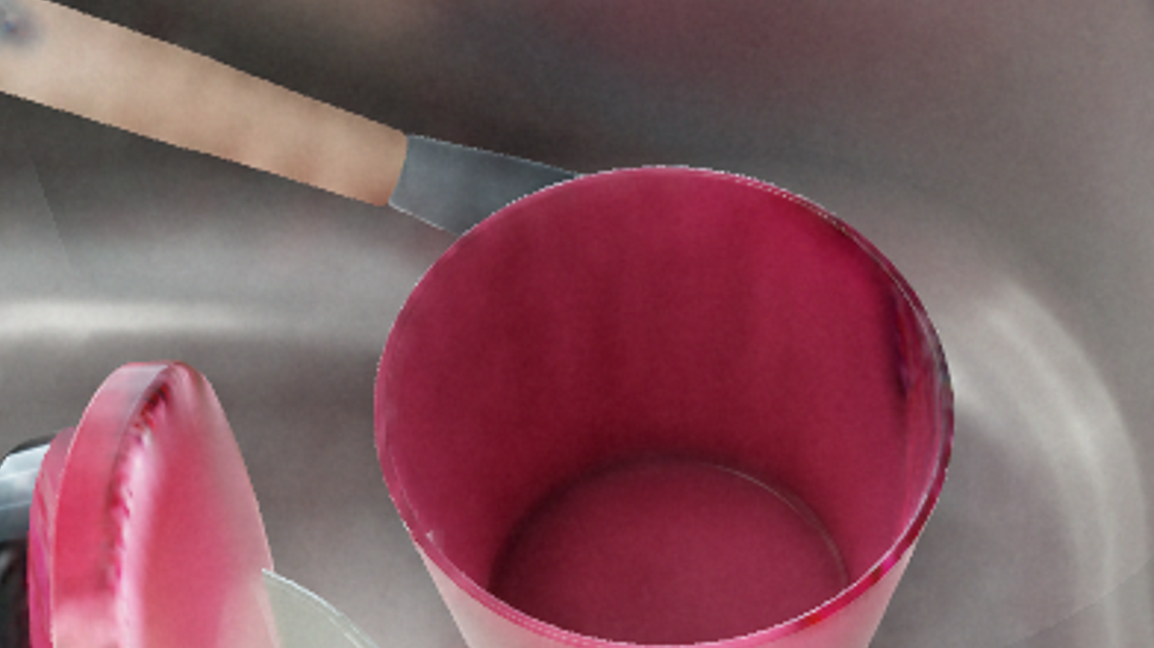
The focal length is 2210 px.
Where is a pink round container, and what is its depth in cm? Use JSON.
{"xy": [678, 396], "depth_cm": 41.3}
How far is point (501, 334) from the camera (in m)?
0.38
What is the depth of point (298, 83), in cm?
41.7
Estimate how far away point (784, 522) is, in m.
0.42
